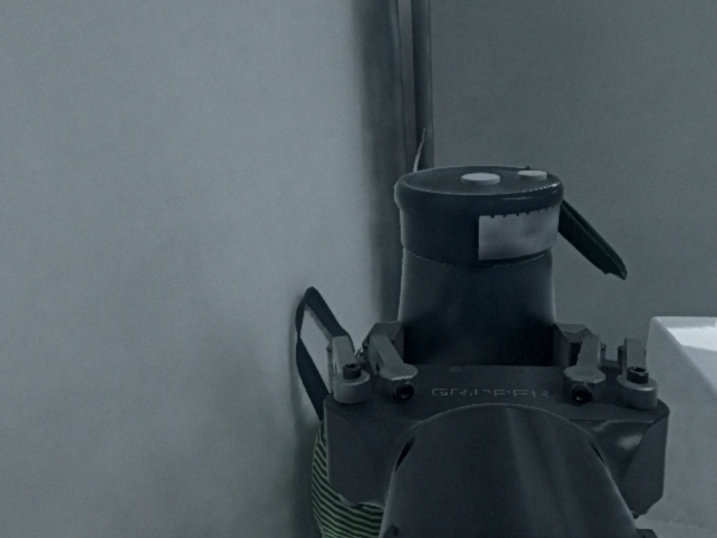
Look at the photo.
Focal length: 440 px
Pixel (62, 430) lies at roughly 21.3 cm from the camera.
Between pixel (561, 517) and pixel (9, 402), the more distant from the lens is pixel (9, 402).
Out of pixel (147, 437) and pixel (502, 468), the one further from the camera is pixel (147, 437).
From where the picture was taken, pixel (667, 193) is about 58.5 cm away.
